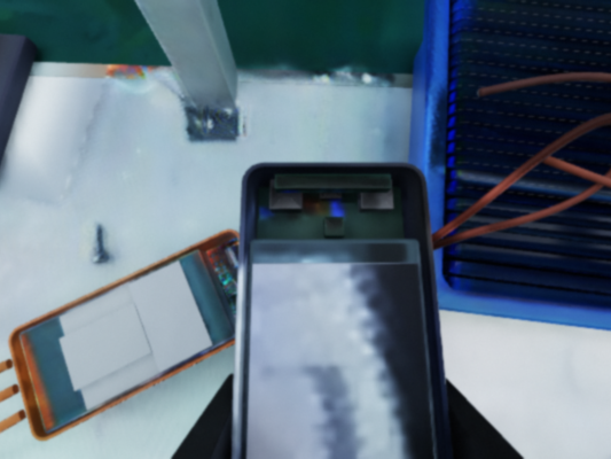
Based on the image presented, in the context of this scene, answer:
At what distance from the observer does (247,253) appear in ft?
0.322

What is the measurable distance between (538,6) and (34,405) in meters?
0.412

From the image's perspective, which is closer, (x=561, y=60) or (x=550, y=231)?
(x=550, y=231)

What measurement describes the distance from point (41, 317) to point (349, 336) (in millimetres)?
190

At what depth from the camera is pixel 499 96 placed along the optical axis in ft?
0.579

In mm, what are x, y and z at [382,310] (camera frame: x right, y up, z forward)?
(26, -27, 93)

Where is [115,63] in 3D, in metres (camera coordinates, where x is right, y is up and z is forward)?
(-0.181, 0.157, 0.264)

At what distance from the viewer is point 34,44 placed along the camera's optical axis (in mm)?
259

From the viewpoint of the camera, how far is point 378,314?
93mm

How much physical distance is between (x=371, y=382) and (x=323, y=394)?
0.016 meters

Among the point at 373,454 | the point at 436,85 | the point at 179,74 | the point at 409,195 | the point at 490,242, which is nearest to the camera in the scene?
the point at 373,454

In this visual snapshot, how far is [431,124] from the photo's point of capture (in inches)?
6.98

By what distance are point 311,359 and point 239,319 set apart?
2.7 centimetres

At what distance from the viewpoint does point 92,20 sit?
0.274 m

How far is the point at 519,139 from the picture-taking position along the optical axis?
170 mm

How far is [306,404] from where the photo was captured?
0.287ft

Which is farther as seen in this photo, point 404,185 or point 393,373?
point 404,185

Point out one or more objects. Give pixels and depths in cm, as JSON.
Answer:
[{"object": "open black power bank", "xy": [322, 370], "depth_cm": 8.9}, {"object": "orange power bank case", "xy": [33, 336], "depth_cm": 16.8}]
